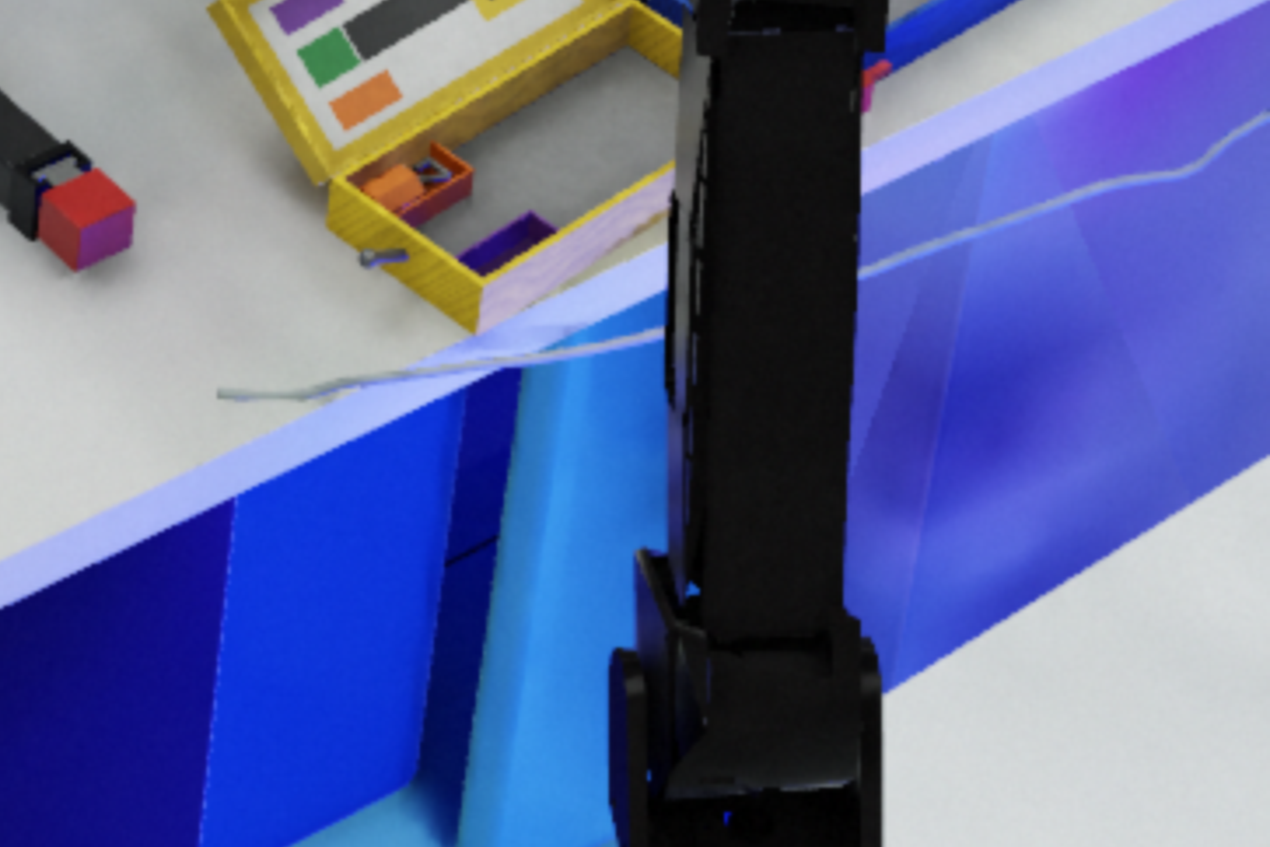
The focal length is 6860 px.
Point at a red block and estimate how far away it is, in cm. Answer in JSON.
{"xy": [92, 208], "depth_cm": 240.7}
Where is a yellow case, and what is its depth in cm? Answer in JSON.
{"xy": [565, 176], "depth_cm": 247.0}
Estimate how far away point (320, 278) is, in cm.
242.6
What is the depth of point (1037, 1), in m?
2.57
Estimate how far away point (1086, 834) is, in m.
2.24
